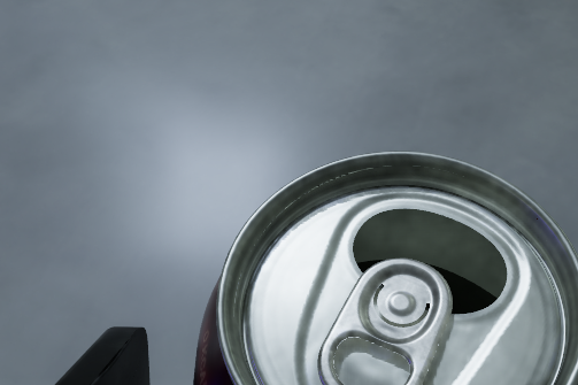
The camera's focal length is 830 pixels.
1. Gripper-to-spot at pixel (553, 210) alignment offset, please. Round it.
6 cm to the right; 1 cm up
2. Going by the picture from the wrist, should the gripper shift up or shift down to point at the spot at pixel (6, 113)?
up
3. Please find the distance between the spot at pixel (95, 314) and the gripper's fingertips. Round it.
12 cm
4. Which way should the end effector shift to line up with the spot at pixel (6, 113), left or right?
left
5. Would the hand remain short of the spot at pixel (553, 210) following a 25 cm forward move along its axis? Return a boolean.
false
6. the depth at the spot at pixel (6, 113)? Round it.
31 cm
